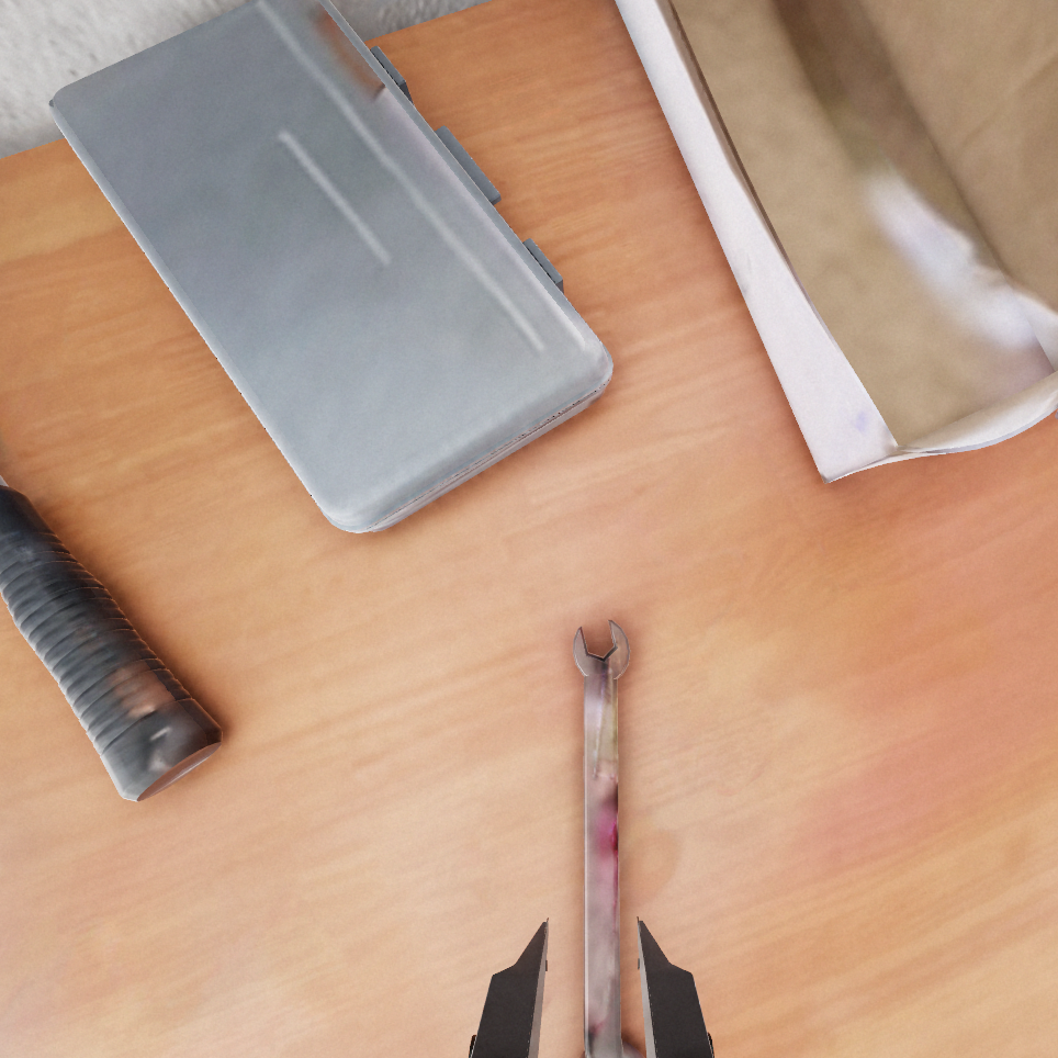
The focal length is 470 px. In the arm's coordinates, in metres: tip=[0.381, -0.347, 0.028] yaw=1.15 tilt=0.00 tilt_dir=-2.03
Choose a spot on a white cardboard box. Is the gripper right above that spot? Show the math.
White cardboard box: at (910, 96)
Spot straight below the gripper: (591, 884)
Error right in the image ≈ 0.159 m
Error up in the image ≈ 0.357 m
Image right, in the arm's axes = (cos(yaw), sin(yaw)) = (cos(1.15), sin(1.15)) = (0.408, 0.913)
Image up, in the arm's axes = (-sin(yaw), cos(yaw)) = (-0.913, 0.408)
Move = error right · image right + error up · image up = 0.159 · (0.408, 0.913) + 0.357 · (-0.913, 0.408) = (-0.261, 0.291) m
New position = tip + move = (0.381, -0.347) + (-0.261, 0.291) = (0.120, -0.056) m
Distance to move = √((-0.261)² + 0.291²) = 0.391 m
Lined up (within 0.02 m)? 0.391 ≥ 0.02, so no
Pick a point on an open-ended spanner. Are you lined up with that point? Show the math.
Open-ended spanner: at (607, 1056)
Spot straight below the gripper: (591, 884)
Error right in the image ≈ 0.006 m
Error up in the image ≈ -0.057 m
Image right, in the arm's axes = (cos(yaw), sin(yaw)) = (cos(1.15), sin(1.15)) = (0.408, 0.913)
Image up, in the arm's axes = (-sin(yaw), cos(yaw)) = (-0.913, 0.408)
Move = error right · image right + error up · image up = 0.006 · (0.408, 0.913) + (-0.057) · (-0.913, 0.408) = (0.054, -0.018) m
New position = tip + move = (0.381, -0.347) + (0.054, -0.018) = (0.435, -0.365) m
Distance to move = √(0.054² + (-0.018)²) = 0.057 m
Lined up (within 0.02 m)? 0.057 ≥ 0.02, so no
